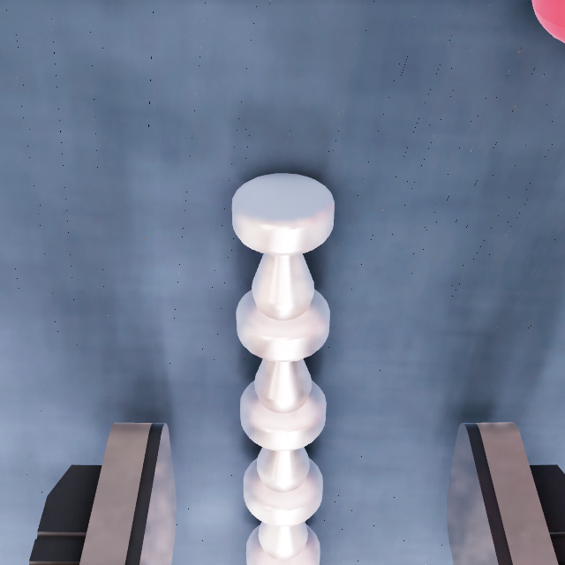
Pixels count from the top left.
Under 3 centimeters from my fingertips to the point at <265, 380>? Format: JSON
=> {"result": true}
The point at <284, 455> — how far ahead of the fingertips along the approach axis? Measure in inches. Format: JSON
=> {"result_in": 0.2}
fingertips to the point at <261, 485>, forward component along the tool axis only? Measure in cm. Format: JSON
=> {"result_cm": 0.6}
